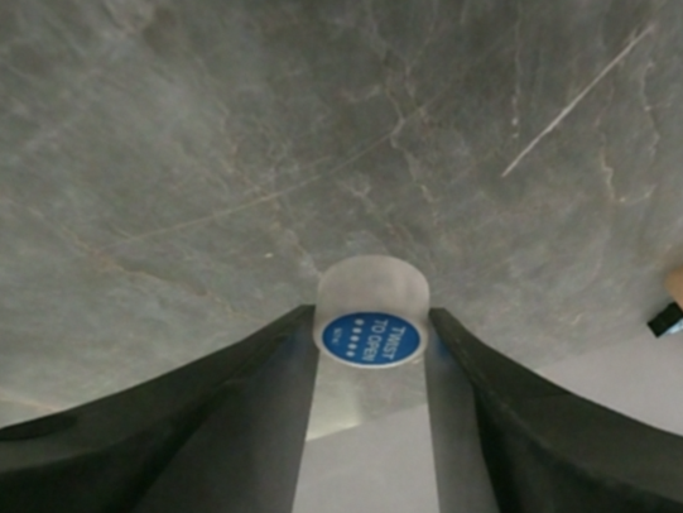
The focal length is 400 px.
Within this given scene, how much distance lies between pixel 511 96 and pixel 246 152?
9.0 cm

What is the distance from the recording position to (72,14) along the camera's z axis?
0.10m

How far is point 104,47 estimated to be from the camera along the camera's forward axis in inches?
3.97

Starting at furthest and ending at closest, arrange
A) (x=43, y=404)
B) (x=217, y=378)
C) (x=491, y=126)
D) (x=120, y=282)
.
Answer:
(x=43, y=404) > (x=120, y=282) > (x=491, y=126) > (x=217, y=378)

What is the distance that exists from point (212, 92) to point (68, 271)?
0.09 m

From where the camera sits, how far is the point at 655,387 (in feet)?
1.47

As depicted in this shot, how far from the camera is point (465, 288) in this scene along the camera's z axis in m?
0.24

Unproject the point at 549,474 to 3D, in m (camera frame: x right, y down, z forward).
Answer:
(0.017, 0.018, 0.031)

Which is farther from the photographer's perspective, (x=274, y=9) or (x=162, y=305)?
(x=162, y=305)

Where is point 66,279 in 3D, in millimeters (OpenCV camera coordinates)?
(-98, 8, 164)

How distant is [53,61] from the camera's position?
0.10 metres

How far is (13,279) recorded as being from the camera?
159 mm

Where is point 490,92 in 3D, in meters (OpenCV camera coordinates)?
(0.051, -0.055, 0.126)

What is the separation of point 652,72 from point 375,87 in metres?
0.10

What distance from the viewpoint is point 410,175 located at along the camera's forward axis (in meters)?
0.15

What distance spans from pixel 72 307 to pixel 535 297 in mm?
264

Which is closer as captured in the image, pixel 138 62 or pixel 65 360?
pixel 138 62

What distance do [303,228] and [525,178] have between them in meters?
0.10

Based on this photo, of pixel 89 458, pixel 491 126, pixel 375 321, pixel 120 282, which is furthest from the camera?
pixel 120 282

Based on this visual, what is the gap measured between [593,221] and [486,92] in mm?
126

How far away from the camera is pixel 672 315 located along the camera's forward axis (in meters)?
0.36

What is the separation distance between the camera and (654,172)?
0.18m

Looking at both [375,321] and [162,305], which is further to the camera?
[162,305]
